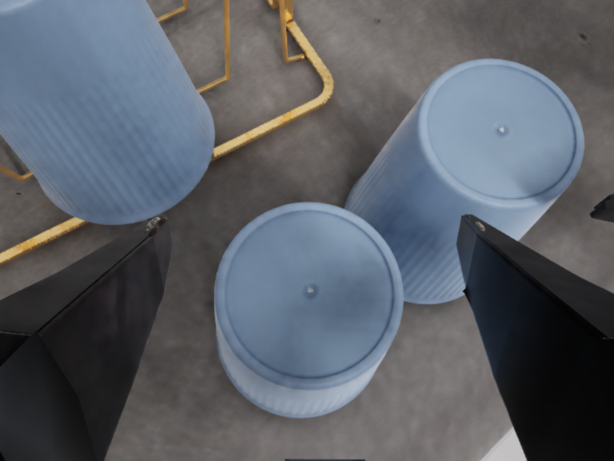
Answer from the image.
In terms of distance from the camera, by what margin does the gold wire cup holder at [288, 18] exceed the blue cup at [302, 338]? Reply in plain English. The depth offset of the gold wire cup holder at [288, 18] relative to the blue cup at [302, 338] is 0.151 m.
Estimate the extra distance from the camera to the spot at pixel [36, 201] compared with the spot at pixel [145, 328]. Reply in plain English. The spot at pixel [36, 201] sits deeper in the scene than the spot at pixel [145, 328], by 0.150 m.
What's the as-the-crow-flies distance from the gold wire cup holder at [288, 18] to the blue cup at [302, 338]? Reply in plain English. Taking depth into account, the gold wire cup holder at [288, 18] and the blue cup at [302, 338] are 0.218 m apart.
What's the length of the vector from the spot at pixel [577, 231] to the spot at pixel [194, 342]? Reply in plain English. The spot at pixel [577, 231] and the spot at pixel [194, 342] sit about 0.212 m from each other.
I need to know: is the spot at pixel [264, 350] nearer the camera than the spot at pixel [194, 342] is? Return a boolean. true
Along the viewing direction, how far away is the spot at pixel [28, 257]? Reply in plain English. The distance from the camera to the spot at pixel [28, 257] is 0.254 m.
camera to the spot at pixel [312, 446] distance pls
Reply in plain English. The spot at pixel [312, 446] appears at a camera distance of 0.232 m.
